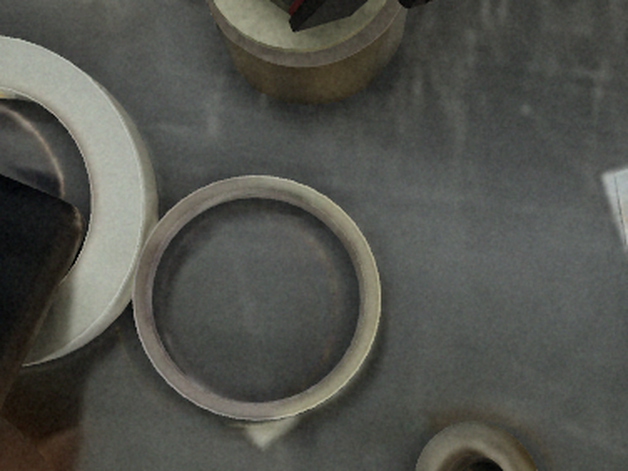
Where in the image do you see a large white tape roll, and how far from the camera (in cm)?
(97,119), 45.9 cm

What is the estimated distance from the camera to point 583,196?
1.574 feet

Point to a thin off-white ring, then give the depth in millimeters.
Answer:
[142,273], 458 millimeters

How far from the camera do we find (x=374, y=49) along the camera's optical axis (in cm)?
43.7

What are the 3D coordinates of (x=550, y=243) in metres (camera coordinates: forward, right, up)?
(0.478, 0.090, -0.003)

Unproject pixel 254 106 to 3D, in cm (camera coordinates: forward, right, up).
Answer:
(48.8, -2.4, 5.2)

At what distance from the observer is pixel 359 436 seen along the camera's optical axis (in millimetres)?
473

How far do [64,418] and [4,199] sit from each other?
9.0 cm

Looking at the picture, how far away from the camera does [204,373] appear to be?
47.7cm

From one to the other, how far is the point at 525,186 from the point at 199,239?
0.421ft

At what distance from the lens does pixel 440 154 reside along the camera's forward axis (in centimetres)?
48.3

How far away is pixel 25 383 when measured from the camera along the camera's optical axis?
1.571 ft

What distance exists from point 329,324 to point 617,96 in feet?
0.47

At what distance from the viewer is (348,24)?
415 millimetres

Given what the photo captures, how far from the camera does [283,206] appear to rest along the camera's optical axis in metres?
0.48

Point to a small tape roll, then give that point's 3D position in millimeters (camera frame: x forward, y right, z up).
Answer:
(433, 463), at (437, 42, -81)

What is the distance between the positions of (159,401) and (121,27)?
15.2cm
